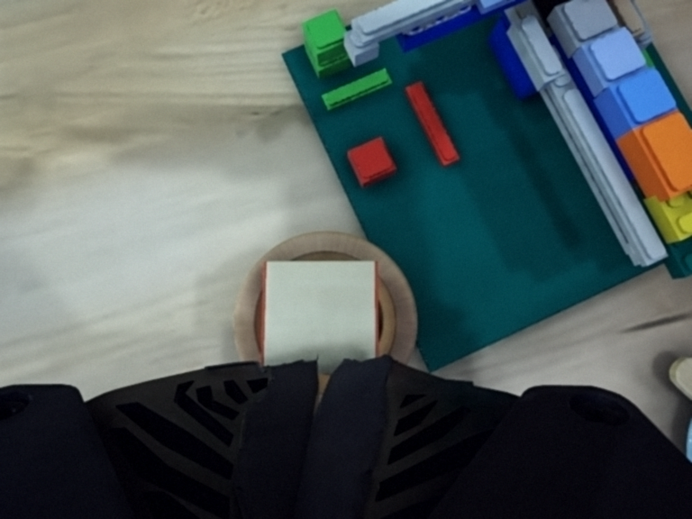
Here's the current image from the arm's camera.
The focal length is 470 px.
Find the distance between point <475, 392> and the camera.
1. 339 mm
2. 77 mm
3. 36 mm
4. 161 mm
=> 2
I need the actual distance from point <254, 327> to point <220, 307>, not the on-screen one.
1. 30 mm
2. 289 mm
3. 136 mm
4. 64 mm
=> 4
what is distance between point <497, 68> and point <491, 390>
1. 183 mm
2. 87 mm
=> 1
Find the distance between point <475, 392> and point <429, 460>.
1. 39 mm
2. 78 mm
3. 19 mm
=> 3
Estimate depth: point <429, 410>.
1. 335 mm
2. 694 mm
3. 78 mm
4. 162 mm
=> 3
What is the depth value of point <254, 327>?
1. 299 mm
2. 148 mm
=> 2
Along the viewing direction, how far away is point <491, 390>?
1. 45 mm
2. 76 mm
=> 2
